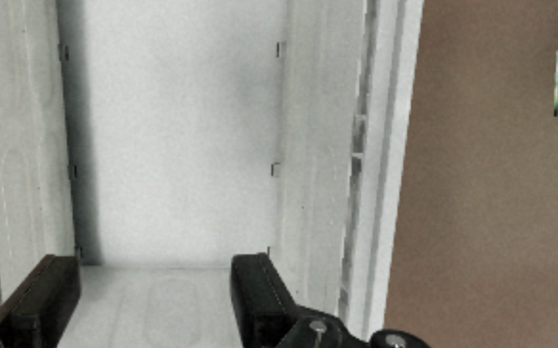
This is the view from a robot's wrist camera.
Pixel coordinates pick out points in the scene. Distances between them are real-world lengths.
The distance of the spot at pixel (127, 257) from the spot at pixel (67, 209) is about 3.9 inches.
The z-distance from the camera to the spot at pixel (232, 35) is 15.8 inches.
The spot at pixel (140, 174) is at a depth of 16.1 inches.
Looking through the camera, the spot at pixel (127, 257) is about 16.9 inches away.
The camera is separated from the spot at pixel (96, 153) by 15.3 inches.
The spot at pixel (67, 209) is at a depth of 14.9 inches.
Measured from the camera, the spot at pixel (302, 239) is 14.2 inches away.
